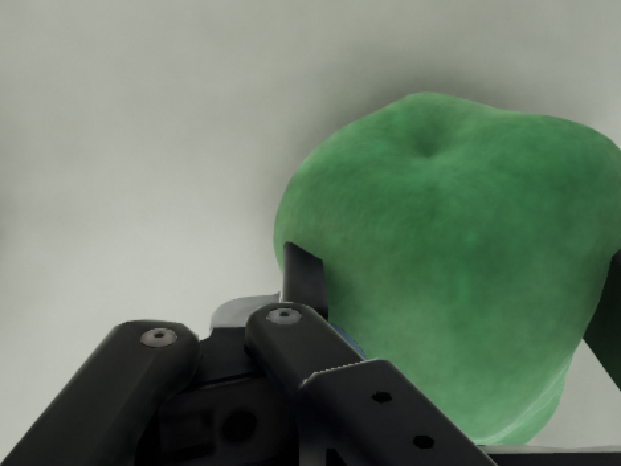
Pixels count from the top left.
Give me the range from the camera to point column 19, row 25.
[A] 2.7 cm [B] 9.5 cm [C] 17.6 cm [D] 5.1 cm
C
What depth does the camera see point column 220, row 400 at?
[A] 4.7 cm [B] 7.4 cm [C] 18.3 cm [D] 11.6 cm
D
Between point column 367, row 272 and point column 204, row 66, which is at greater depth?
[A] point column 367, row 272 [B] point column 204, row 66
B
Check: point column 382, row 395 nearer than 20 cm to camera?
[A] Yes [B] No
A
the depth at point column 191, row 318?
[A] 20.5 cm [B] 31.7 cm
A
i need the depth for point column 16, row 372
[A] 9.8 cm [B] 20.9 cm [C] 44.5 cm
B
